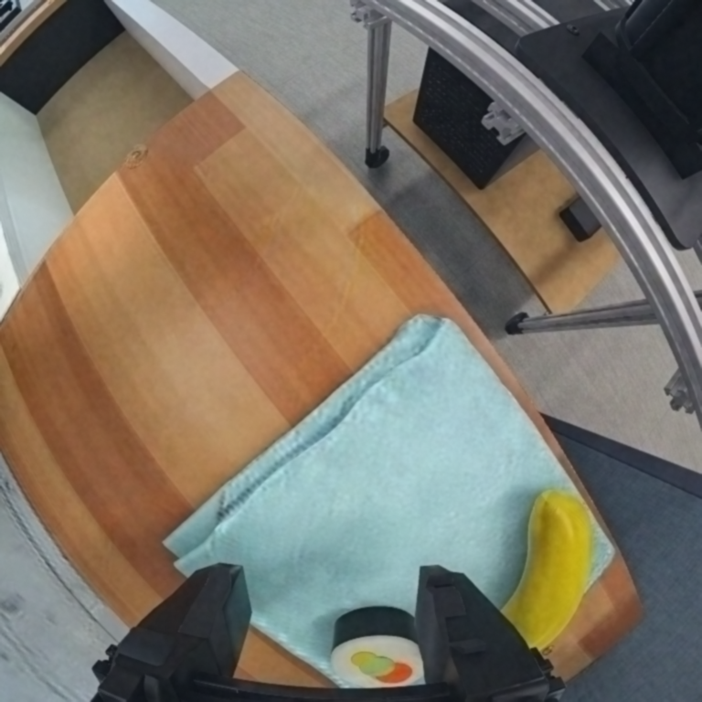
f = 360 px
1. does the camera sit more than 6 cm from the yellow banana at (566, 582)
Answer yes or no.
yes
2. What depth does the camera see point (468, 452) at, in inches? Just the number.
5
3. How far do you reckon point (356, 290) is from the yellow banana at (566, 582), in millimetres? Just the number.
131
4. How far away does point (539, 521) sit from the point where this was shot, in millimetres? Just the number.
97
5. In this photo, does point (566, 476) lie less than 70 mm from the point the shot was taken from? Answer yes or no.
no
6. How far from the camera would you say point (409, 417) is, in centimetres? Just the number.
12
